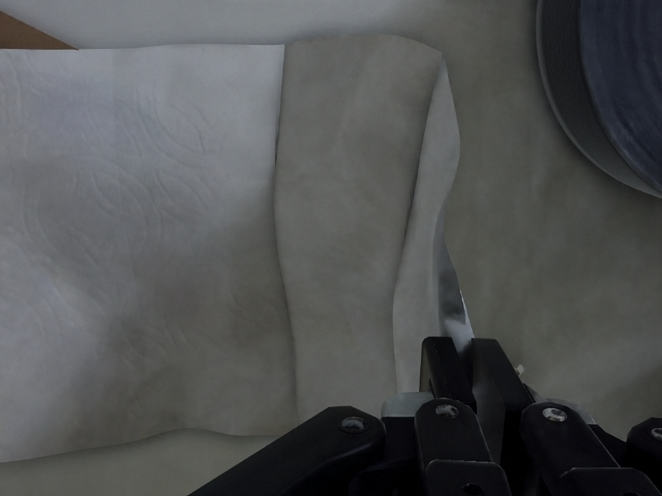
Estimate how far the brown sheet at (15, 37) sits to the left or right of the gripper tips. [cm] left by 16.3
Distance from the jaw tips to the brown sheet at (15, 37) along the approach axis, in cm? Digits only. 11.3
